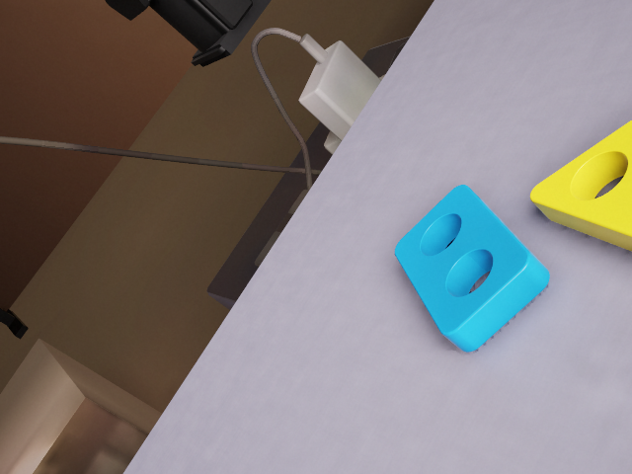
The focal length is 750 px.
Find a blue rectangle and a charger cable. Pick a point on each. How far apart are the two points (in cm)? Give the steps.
Blue rectangle: pixel (481, 231), depth: about 17.4 cm
Charger cable: pixel (284, 114), depth: about 53.3 cm
Offset across the image: about 10.5 cm
Depth offset = 53.3 - 17.4 = 35.9 cm
Distance = sqrt(offset across the image^2 + depth offset^2) = sqrt(10.5^2 + 35.9^2) = 37.4 cm
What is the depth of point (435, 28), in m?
0.29
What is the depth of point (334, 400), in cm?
19.1
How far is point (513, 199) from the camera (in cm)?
18.7
